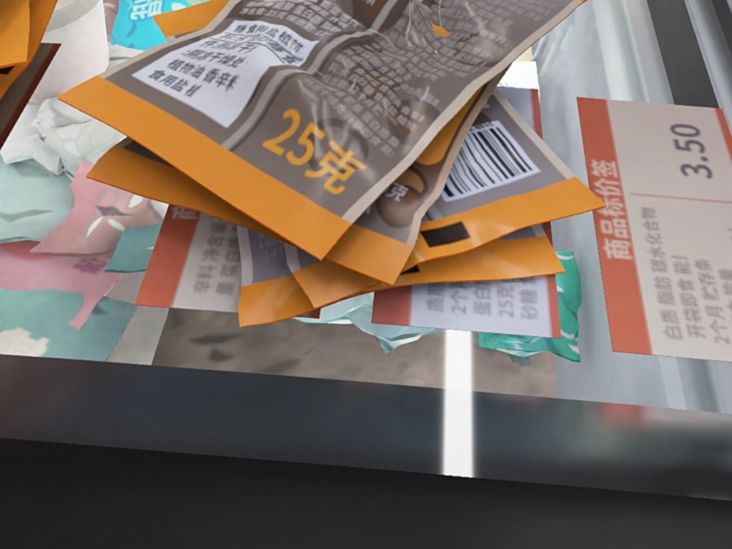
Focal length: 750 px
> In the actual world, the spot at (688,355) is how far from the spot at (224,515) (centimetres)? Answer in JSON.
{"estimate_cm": 10.1}
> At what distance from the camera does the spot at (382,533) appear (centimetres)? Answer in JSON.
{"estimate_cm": 12.6}
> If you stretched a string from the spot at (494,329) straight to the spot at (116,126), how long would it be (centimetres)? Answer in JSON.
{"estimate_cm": 9.1}
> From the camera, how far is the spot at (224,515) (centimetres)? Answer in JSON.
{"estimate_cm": 12.7}
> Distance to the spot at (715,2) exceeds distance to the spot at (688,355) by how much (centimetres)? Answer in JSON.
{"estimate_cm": 10.4}
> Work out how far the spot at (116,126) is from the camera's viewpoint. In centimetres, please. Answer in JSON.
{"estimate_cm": 15.7}
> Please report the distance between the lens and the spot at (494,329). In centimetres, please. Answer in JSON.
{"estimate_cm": 16.3}
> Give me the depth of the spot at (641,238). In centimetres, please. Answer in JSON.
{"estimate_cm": 18.1}
